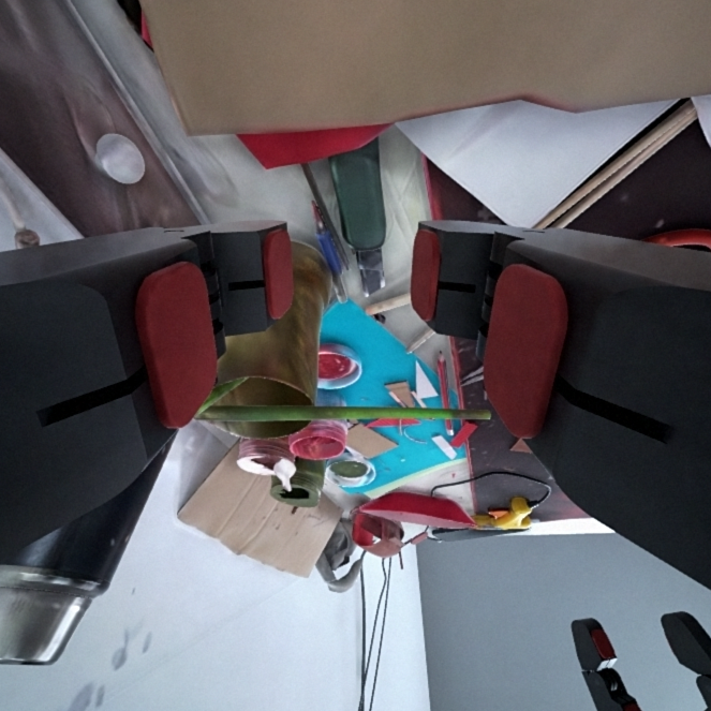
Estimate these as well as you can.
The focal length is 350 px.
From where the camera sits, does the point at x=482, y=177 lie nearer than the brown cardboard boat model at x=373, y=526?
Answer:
Yes.
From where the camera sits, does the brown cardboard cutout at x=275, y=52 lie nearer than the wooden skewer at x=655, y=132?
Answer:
Yes.
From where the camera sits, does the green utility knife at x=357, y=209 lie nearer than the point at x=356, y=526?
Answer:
Yes.
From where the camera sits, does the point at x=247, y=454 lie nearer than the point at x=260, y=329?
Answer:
No.
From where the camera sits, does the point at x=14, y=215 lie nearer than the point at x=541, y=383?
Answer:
No.
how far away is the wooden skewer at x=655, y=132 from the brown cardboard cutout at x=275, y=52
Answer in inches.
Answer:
7.4
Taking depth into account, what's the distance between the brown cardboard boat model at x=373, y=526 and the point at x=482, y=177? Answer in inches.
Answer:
26.2
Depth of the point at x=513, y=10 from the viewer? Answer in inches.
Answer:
4.3
